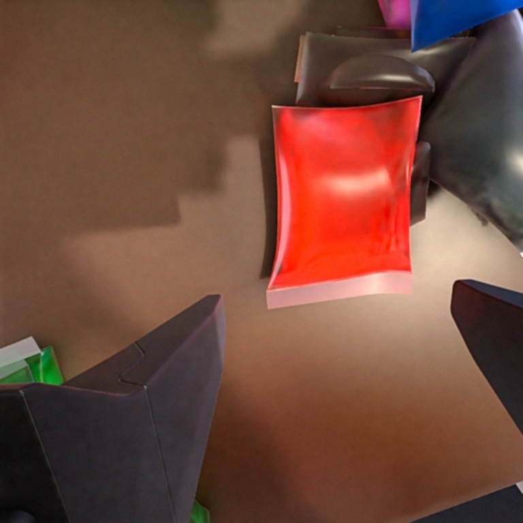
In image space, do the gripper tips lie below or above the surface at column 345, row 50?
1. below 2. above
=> 1
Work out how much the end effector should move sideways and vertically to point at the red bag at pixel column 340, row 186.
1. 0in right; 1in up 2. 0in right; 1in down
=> 1
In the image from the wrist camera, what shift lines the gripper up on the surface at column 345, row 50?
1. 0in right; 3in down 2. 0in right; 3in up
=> 2
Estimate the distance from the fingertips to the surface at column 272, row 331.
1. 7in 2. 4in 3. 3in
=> 3
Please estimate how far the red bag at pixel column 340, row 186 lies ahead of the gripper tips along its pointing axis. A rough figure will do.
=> 1in
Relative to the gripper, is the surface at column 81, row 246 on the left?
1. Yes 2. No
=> 1
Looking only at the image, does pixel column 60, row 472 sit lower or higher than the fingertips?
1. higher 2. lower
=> 2
